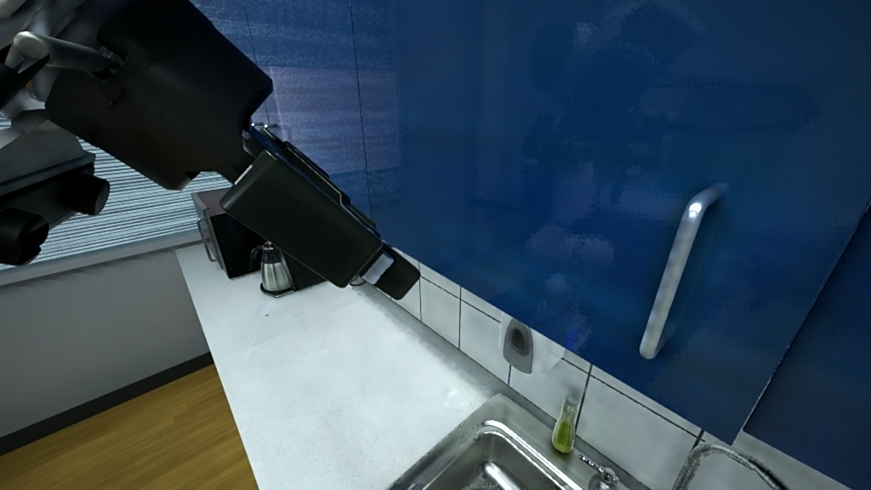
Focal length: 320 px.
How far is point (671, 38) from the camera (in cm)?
17.2
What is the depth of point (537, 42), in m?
0.228
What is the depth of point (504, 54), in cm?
25.0
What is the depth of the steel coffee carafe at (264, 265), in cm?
140.7
